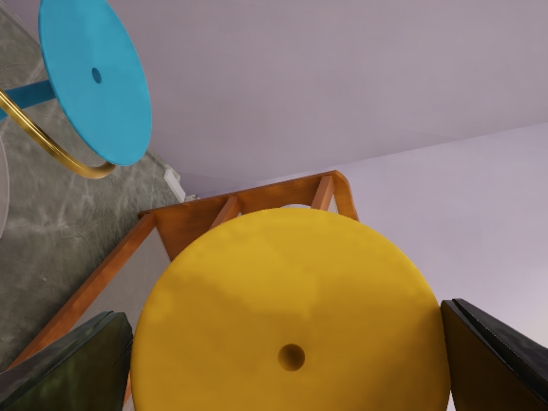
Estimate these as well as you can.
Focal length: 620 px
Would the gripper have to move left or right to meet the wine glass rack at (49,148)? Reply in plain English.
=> To reach the wine glass rack at (49,148), the hand has to go left.
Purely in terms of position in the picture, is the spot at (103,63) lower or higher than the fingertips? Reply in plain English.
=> In the picture, the spot at (103,63) appears higher than the fingertips.
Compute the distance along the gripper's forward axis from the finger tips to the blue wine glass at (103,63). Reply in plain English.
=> Along the gripper's pointing direction, the blue wine glass at (103,63) lies ahead of the fingertips by 139 mm.
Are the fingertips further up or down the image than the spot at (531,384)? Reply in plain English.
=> The fingertips are further up in the image.
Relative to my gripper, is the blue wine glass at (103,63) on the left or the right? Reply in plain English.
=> To bring the tool in line with the blue wine glass at (103,63), nudge it left.
